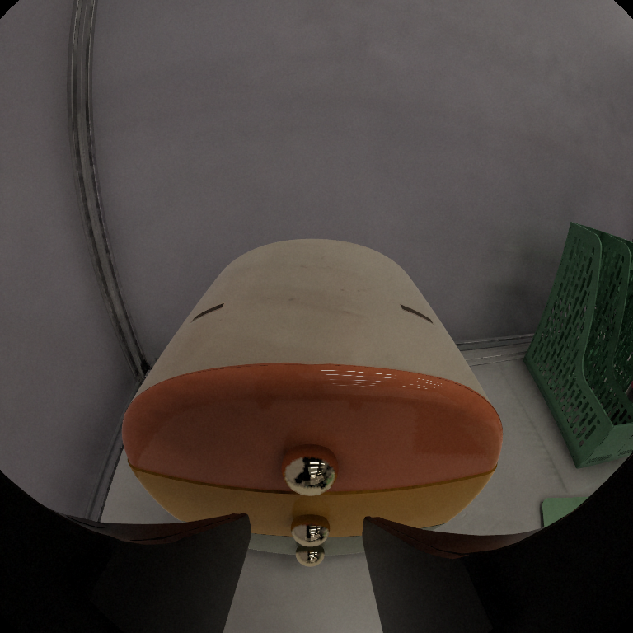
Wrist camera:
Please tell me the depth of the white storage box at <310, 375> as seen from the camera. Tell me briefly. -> About 10.0 centimeters.
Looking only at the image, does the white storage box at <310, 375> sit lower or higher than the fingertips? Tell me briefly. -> The white storage box at <310, 375> is higher in the image.
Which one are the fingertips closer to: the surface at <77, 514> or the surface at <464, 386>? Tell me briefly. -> It's the surface at <464, 386> that's closer.
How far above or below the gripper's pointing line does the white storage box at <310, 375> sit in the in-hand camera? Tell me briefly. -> Move 4.6 centimeters up.
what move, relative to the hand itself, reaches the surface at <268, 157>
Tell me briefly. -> 6.1 centimeters left, 22.3 centimeters up and 32.1 centimeters forward, relative to the hand.
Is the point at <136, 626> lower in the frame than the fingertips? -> Yes.
